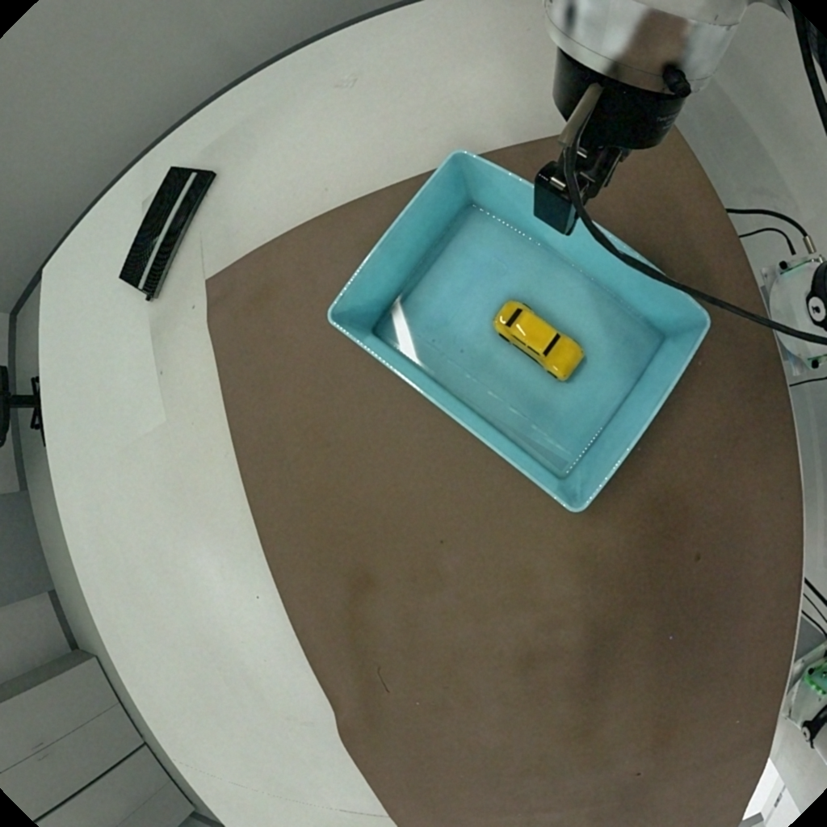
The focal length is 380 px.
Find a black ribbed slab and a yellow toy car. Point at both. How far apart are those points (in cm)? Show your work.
Black ribbed slab: pixel (183, 194), depth: about 55.2 cm
Yellow toy car: pixel (547, 350), depth: about 39.1 cm
Gap across the image: about 67.2 cm
Depth gap = 55.2 - 39.1 = 16.1 cm
Total distance = sqrt(gap across the image^2 + depth gap^2) = sqrt(67.2^2 + 16.1^2) = 69.1 cm
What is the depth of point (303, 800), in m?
0.546
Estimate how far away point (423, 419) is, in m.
0.463
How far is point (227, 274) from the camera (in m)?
0.538
